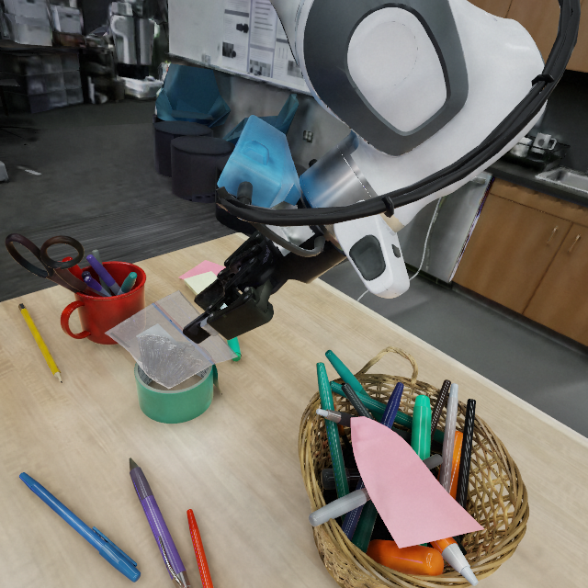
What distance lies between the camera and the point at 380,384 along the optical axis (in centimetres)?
38.3

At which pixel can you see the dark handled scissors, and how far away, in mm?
[57,270], 442 mm

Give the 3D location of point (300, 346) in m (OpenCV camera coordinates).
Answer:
(0.010, 0.075, 0.576)

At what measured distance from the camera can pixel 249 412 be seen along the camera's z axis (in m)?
0.470

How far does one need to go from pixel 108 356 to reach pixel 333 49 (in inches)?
17.32

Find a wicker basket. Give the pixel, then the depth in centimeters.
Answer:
[487,559], 25.3 centimeters

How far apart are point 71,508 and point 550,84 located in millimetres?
462

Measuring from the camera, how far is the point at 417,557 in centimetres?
25.2

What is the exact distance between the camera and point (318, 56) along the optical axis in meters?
0.238

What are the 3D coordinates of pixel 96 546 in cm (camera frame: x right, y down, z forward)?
(-16.1, 20.6, 33.0)

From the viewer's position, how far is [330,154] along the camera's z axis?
1.042 ft

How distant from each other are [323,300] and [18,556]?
1.603ft

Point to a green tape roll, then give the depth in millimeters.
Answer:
[192,401], 436 millimeters

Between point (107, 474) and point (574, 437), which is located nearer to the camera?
point (107, 474)

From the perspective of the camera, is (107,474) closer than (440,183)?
No

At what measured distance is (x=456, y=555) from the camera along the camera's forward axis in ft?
0.818

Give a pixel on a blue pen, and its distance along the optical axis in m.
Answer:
(114, 558), 0.323 m

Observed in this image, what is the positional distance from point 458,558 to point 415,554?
0.025 meters

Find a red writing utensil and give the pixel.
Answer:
[197, 536]

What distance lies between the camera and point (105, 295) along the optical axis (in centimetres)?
51.0

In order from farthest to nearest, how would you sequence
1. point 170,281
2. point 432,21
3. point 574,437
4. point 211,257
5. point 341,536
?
point 211,257 > point 170,281 > point 574,437 > point 341,536 > point 432,21

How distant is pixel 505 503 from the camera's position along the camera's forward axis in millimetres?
417
